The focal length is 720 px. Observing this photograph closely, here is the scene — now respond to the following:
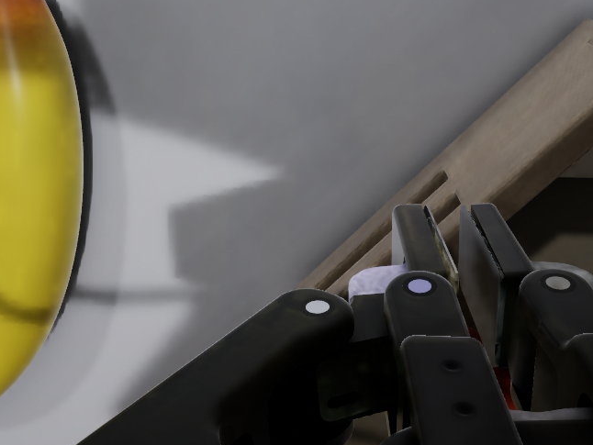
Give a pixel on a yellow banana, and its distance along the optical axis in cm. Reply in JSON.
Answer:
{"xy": [31, 56], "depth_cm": 20.3}

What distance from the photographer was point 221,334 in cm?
27.6

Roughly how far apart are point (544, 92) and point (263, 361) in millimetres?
143

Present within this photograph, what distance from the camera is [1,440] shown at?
300 mm

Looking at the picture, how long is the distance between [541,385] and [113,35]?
0.174 metres

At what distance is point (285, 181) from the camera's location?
9.84 inches

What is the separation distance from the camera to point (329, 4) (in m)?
0.225

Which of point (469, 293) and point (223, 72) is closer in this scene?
point (469, 293)

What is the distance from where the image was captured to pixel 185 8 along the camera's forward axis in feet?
0.744

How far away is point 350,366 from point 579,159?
0.335 ft

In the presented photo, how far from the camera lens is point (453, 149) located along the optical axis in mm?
237

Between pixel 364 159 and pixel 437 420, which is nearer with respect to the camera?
pixel 437 420

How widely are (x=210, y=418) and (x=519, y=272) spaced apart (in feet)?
0.223

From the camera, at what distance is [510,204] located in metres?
0.194

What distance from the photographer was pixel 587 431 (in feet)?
0.309

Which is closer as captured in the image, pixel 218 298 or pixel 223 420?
pixel 223 420

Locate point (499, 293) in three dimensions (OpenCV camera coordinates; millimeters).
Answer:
(38, 13, 136)

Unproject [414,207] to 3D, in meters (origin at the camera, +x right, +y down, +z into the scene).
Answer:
(0.027, -0.003, 0.164)
